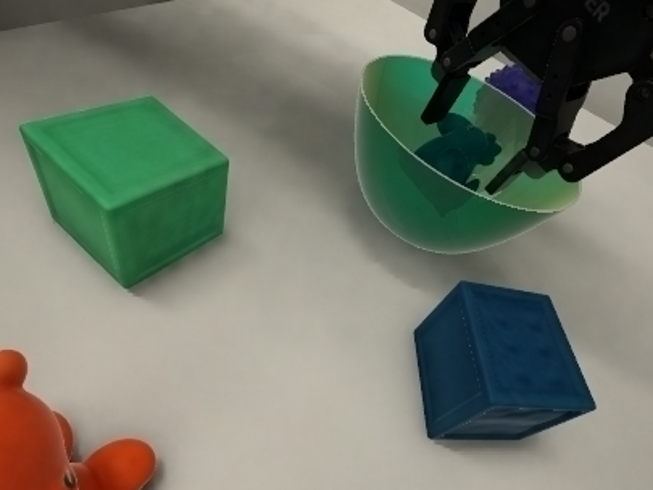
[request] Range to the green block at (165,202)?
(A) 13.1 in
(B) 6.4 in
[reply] B
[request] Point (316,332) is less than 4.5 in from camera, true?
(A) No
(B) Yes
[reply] A
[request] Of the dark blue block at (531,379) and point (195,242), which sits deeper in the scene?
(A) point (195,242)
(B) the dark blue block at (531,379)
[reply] A
